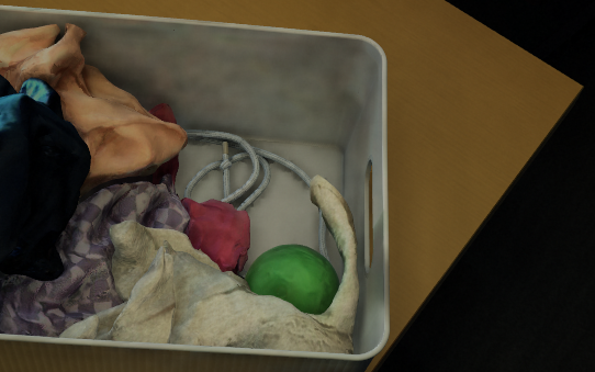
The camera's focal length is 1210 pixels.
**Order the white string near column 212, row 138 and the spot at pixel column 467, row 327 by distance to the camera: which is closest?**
The white string near column 212, row 138.

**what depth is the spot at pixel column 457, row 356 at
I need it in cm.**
186.2 centimetres.

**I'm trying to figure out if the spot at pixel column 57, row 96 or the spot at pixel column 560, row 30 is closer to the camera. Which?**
The spot at pixel column 57, row 96.

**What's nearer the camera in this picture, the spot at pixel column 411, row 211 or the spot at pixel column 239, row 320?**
The spot at pixel column 239, row 320.

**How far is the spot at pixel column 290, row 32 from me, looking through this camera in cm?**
101.3 centimetres.

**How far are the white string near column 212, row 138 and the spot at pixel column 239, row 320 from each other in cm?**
24.7 centimetres.

